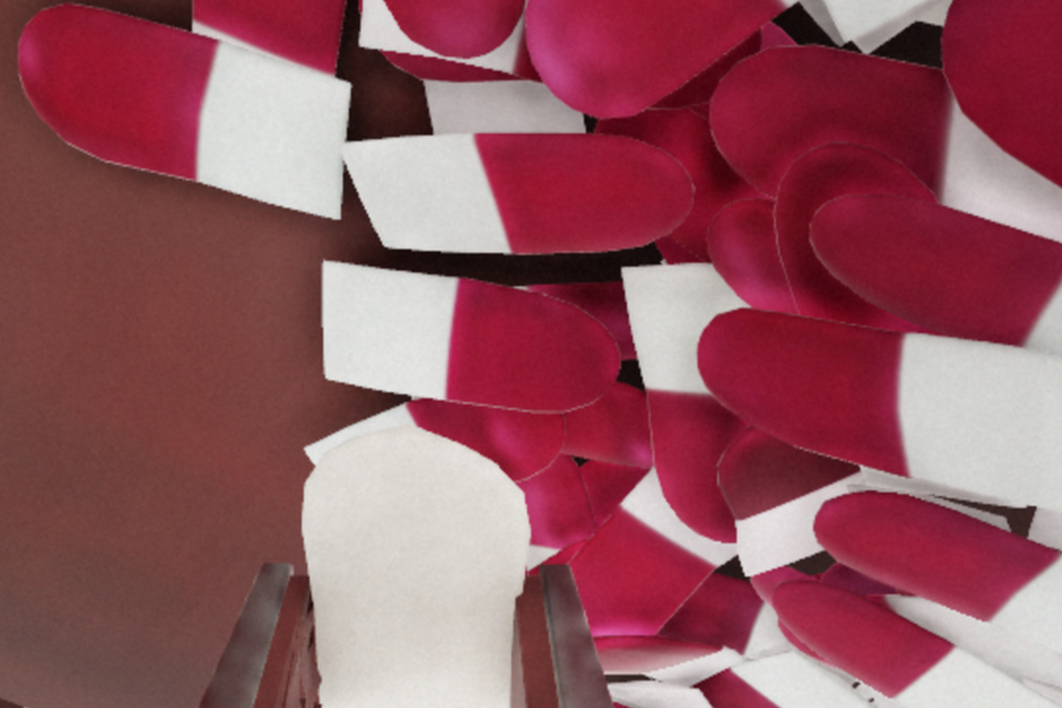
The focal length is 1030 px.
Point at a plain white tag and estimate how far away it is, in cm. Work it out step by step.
Position in the image: (418, 608)
Edge pixels: (309, 576), (524, 576)
Size in the image = 524 - 309 = 215 px
Actual size ≈ 2.3 cm
Depth = focal length × actual size / size in the image = 1030 × 2.3 / 215 = 11.0 cm
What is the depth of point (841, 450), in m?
0.141
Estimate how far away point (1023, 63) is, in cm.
10.5
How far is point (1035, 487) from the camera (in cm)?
12.7
